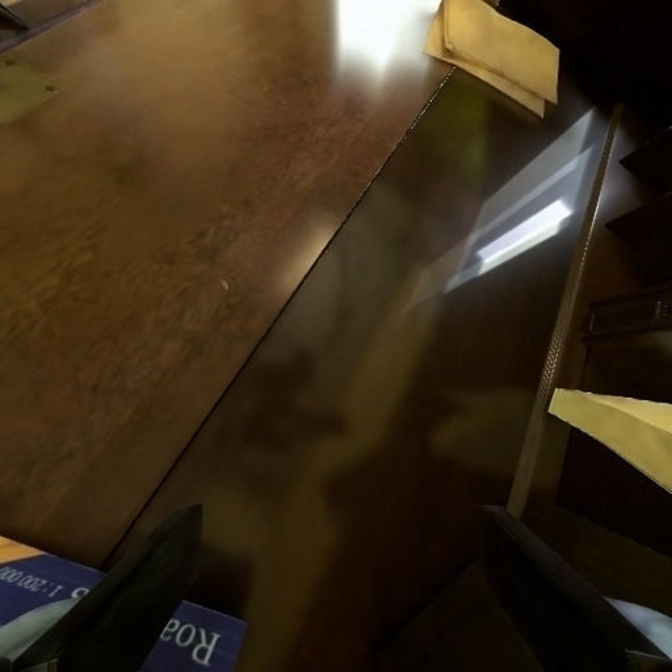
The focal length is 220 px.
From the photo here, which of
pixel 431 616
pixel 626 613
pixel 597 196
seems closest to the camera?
pixel 626 613

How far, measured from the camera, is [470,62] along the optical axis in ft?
0.856

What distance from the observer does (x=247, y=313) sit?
0.155m

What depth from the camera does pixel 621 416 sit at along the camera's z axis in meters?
0.144

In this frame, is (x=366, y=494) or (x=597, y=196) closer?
(x=366, y=494)

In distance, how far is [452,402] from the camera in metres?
0.175

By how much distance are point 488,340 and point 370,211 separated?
0.497ft

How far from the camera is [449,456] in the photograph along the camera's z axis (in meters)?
0.166

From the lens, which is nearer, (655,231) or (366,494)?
(366,494)

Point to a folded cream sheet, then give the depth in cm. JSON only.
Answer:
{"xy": [490, 42], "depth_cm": 26.4}

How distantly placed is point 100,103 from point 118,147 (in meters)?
0.053

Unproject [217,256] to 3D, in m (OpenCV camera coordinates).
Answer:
(-0.087, -0.058, 0.164)

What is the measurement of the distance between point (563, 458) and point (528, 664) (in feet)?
0.449

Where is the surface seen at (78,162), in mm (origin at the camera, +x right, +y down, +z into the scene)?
(-199, -134, 172)

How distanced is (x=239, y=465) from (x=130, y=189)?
0.217 meters

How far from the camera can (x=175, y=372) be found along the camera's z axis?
0.460ft

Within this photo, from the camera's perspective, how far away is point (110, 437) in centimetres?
12.8

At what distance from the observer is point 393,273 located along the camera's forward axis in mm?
185
